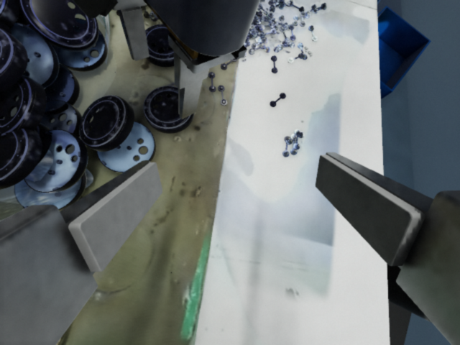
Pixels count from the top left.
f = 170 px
With depth held fixed, what translation aligns the gripper with the point at (170, 92) (millimetres)? Return JSON. Use signs: + is right and down.
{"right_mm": -85, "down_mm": -43}
Should the end effector go left or right so it's aligned with the point at (205, 47)? Return JSON.
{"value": "left"}
How far must the end effector travel sideways and vertically to aim directly at the point at (377, 325) (millimetres)? Return JSON. Count right and down as positive.
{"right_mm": 178, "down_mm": 223}
Is it an upward or downward move in the gripper's image to point at the point at (205, 47)? Return JSON.
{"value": "up"}
